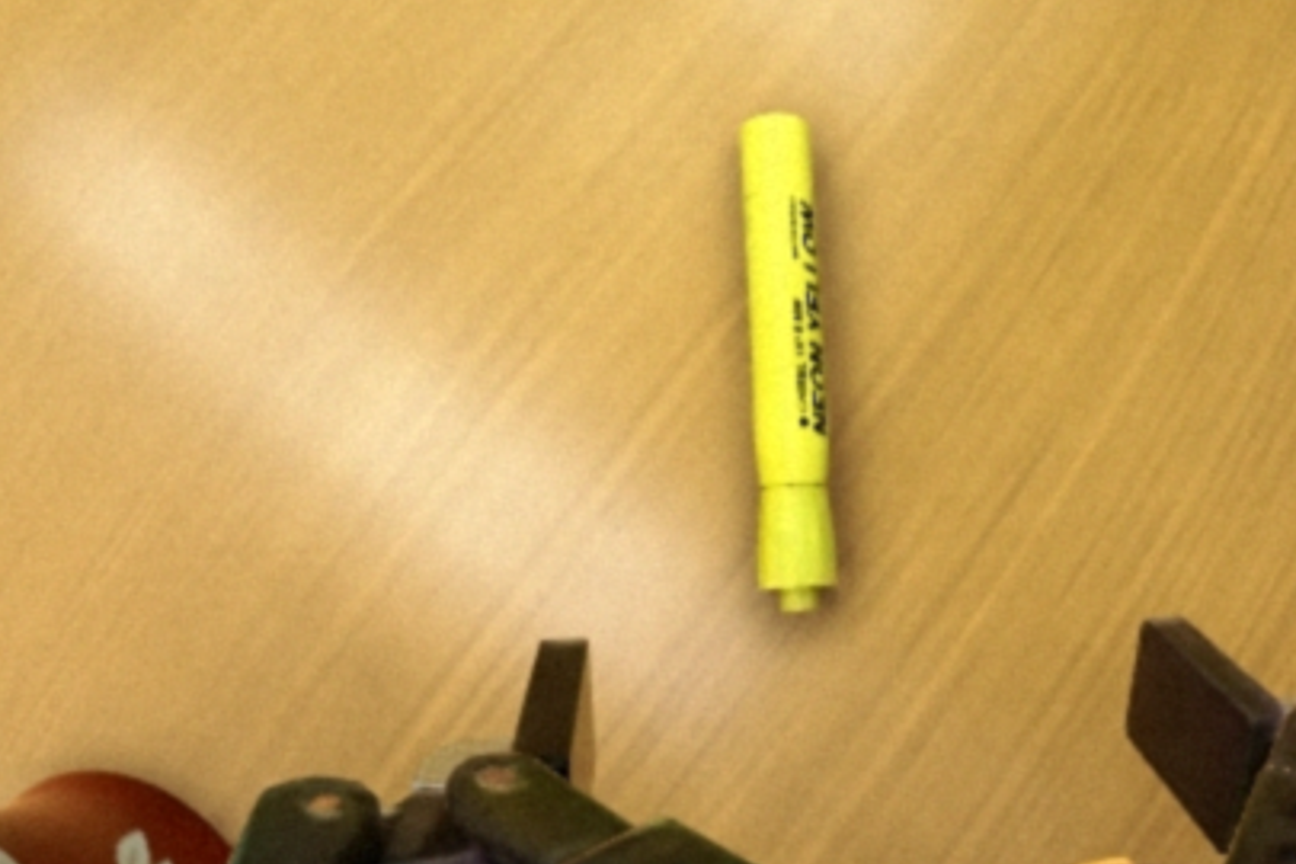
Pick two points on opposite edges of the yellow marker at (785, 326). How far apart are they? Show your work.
Physical size ≈ 9.1 cm
Edge pixels: (773, 115), (794, 485)
Size in pixels = sqrt((794 - 773)^2 + (485 - 115)^2) = 371 px
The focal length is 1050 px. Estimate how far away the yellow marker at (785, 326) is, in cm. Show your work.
Distance = focal length * physical size / size in pixels = 1050 * 9.1 / 371 = 25.8 cm
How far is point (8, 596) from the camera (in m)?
0.233
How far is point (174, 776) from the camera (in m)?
0.231
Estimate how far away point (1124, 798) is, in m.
0.248
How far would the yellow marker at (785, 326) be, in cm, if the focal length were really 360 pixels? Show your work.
Distance = focal length * physical size / size in pixels = 360 * 9.1 / 371 = 8.8 cm
